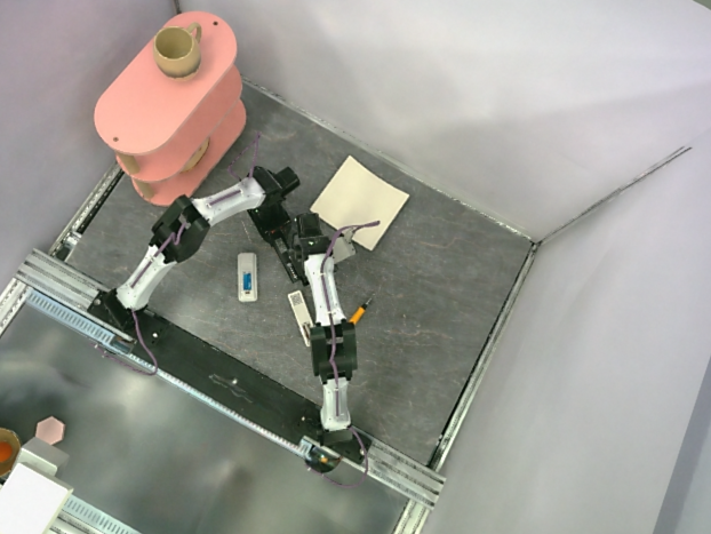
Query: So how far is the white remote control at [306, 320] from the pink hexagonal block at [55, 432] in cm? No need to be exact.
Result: I'd say 67cm.
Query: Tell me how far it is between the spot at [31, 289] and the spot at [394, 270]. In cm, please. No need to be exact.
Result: It's about 96cm.
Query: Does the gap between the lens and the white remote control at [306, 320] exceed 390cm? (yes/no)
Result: No
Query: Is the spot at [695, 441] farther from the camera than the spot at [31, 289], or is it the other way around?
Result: That would be the spot at [31, 289].
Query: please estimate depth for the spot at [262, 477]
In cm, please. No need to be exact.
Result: Around 151cm.
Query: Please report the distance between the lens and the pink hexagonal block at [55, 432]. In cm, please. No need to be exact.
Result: I'd say 147cm.
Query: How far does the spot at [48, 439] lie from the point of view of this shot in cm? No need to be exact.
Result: 146cm from the camera.
